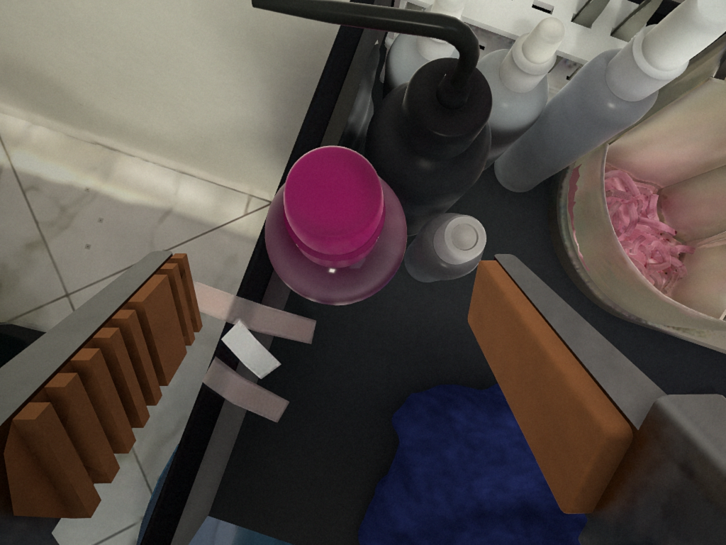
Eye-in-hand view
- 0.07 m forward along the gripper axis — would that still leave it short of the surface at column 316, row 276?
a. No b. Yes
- a
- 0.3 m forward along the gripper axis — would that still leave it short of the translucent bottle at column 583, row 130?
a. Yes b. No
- b
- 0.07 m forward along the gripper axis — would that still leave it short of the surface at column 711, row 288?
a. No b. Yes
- b
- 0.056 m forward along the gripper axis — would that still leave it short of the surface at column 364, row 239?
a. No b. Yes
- a
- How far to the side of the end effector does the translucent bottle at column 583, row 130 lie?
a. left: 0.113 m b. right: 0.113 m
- b
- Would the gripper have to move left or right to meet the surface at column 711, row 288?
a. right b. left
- a
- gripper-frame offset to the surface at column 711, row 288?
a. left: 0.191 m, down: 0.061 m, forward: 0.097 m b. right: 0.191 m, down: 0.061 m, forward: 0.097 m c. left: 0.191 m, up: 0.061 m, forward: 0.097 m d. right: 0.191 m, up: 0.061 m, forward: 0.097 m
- b
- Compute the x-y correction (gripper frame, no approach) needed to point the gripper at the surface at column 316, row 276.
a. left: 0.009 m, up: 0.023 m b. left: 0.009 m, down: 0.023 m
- b
